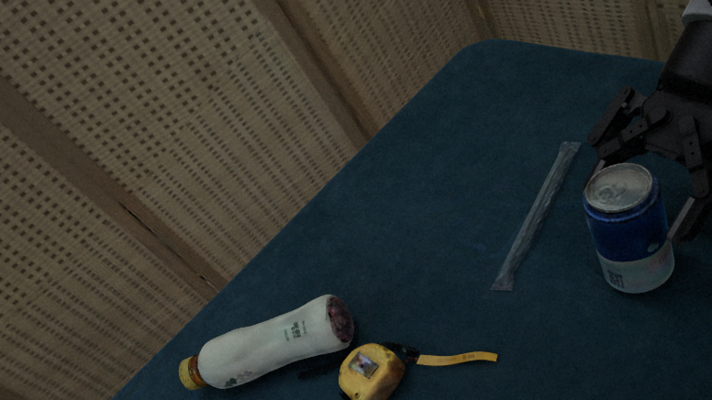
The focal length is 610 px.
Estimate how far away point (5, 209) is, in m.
1.212
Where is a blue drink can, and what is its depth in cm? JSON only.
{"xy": [625, 239], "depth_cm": 50.6}
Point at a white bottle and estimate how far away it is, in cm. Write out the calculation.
Position in the image: (261, 344)
Opposite edges: (262, 322), (278, 367)
Size in pixels = sqrt((278 - 262)**2 + (367 - 322)**2) = 48 px
Real size ~ 5.5 cm
Depth = focal length * real size / size in pixels = 610 * 5.5 / 48 = 69.9 cm
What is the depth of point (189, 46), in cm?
113.9
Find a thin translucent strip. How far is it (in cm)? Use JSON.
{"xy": [520, 250], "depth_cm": 65.2}
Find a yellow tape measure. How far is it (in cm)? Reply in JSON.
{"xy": [380, 366], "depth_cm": 61.8}
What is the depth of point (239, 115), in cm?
124.8
